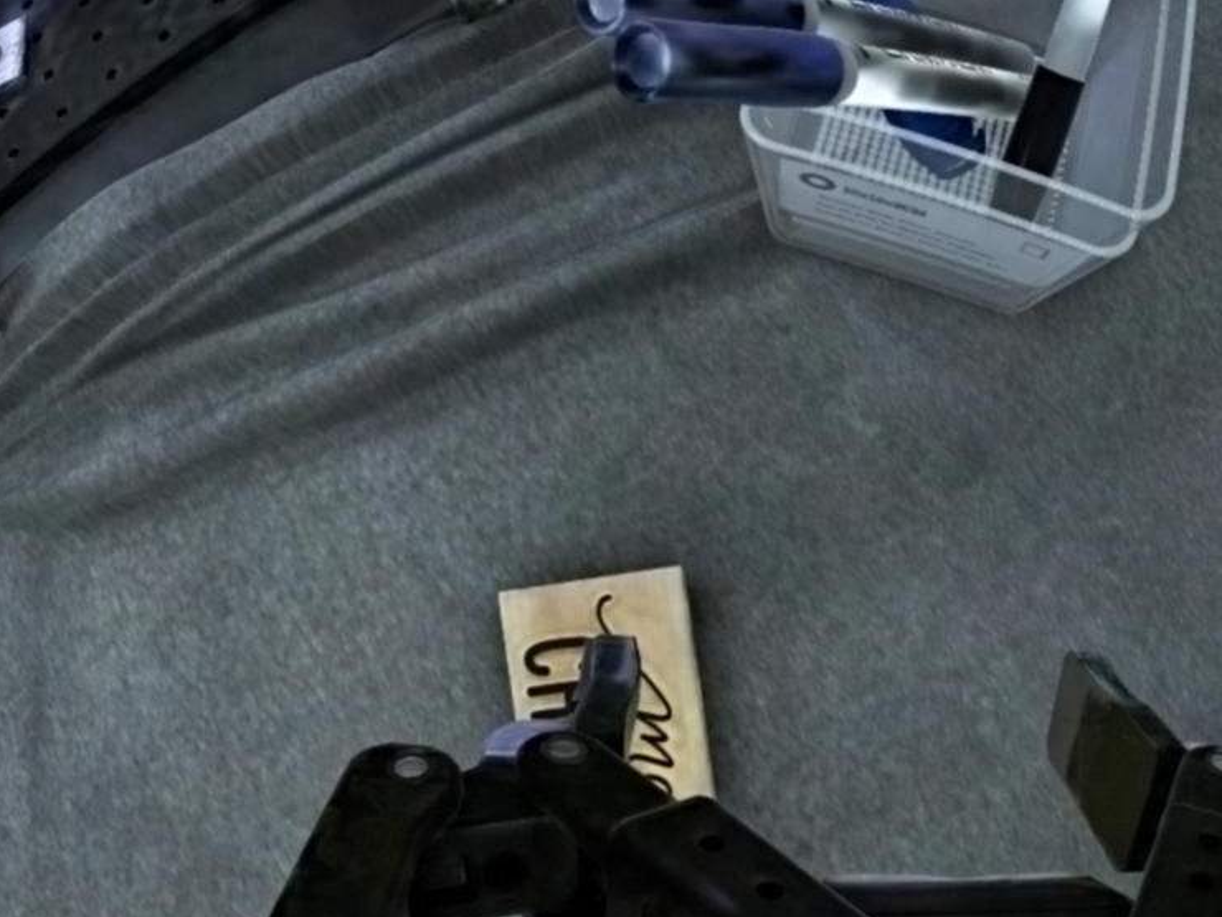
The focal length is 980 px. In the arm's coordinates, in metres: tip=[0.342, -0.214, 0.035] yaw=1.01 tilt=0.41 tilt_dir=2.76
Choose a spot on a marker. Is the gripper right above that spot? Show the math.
Marker: at (664, 55)
Where the gripper would land: (800, 661)
Offset right in the image ≈ -0.036 m
Offset up in the image ≈ 0.104 m
Image right, in the arm's axes = (cos(yaw), sin(yaw)) = (cos(1.01), sin(1.01)) = (0.532, 0.847)
Image up, in the arm's axes = (-sin(yaw), cos(yaw)) = (-0.847, 0.532)
Move = offset right × image right + offset up × image up = -0.036 × (0.532, 0.847) + 0.104 × (-0.847, 0.532) = (-0.107, 0.025) m
Target = tip + move = (0.342, -0.214) + (-0.107, 0.025) = (0.235, -0.189) m
Distance to move = √((-0.107)² + 0.025²) = 0.110 m
Lined up (within 0.02 m)? 0.110 ≥ 0.02, so no
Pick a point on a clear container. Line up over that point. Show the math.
Clear container: at (1016, 261)
Where the gripper would land: (800, 661)
Offset right in the image ≈ 0.049 m
Offset up in the image ≈ 0.105 m
Image right, in the arm's axes = (cos(yaw), sin(yaw)) = (cos(1.01), sin(1.01)) = (0.532, 0.847)
Image up, in the arm's axes = (-sin(yaw), cos(yaw)) = (-0.847, 0.532)
Move = offset right × image right + offset up × image up = 0.049 × (0.532, 0.847) + 0.105 × (-0.847, 0.532) = (-0.063, 0.097) m
Target = tip + move = (0.342, -0.214) + (-0.063, 0.097) = (0.279, -0.117) m
Distance to move = √((-0.063)² + 0.097²) = 0.116 m
Lined up before the move (within 0.02 m)? 0.116 ≥ 0.02, so no
